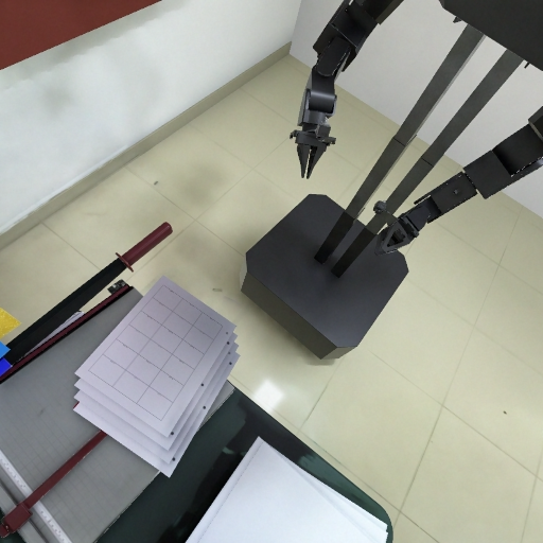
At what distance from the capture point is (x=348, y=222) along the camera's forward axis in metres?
1.314

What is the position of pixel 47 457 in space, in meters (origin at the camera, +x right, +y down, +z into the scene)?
(-0.415, 0.344, 0.661)

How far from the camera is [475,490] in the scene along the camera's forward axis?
5.035ft

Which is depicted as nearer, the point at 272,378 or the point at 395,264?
the point at 272,378

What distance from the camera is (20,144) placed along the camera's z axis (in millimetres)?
1345

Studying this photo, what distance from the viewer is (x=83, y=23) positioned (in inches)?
44.62

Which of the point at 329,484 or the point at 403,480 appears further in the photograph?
the point at 403,480

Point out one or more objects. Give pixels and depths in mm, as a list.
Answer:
- white paper [203, 527]: 634 mm

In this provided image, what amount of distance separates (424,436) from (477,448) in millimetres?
261

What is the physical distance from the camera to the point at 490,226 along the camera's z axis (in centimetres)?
229.3

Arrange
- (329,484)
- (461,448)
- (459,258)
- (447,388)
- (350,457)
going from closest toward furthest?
1. (329,484)
2. (350,457)
3. (461,448)
4. (447,388)
5. (459,258)

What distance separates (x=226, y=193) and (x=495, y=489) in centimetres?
188.9

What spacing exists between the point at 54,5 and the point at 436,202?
123.4cm

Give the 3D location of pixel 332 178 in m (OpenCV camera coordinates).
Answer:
(0.374, -0.569, 2.191)

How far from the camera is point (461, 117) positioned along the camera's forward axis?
2.795 feet

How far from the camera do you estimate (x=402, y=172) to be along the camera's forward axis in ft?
7.711

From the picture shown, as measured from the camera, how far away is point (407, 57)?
2.242 meters

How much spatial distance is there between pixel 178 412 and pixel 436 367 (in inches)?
57.24
